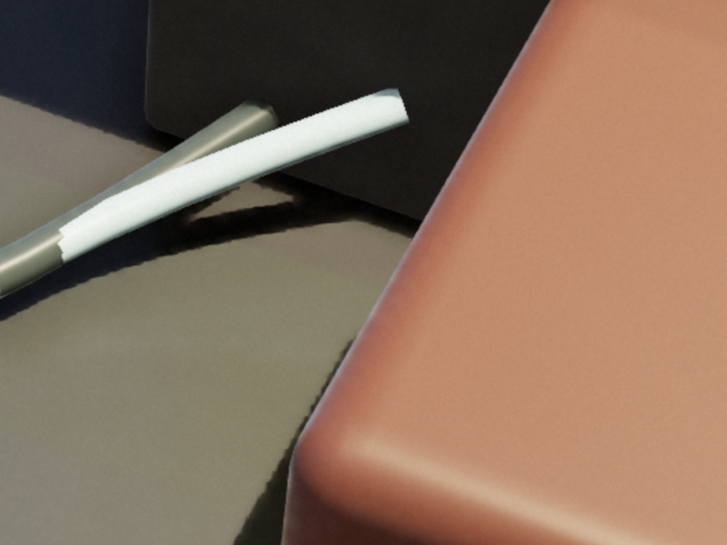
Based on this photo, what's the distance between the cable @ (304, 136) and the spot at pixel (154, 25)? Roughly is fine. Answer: Roughly 0.03 m
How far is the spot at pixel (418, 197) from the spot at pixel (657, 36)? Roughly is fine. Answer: Roughly 0.09 m
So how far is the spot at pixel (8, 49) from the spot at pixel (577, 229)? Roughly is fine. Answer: Roughly 0.15 m
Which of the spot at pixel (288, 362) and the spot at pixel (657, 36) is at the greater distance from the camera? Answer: The spot at pixel (288, 362)
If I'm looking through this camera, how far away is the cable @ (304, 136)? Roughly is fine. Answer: Roughly 0.44 m
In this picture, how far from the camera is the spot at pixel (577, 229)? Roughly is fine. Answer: Roughly 0.35 m
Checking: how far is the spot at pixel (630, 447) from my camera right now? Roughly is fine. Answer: Roughly 0.33 m
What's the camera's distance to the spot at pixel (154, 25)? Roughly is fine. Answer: Roughly 0.45 m
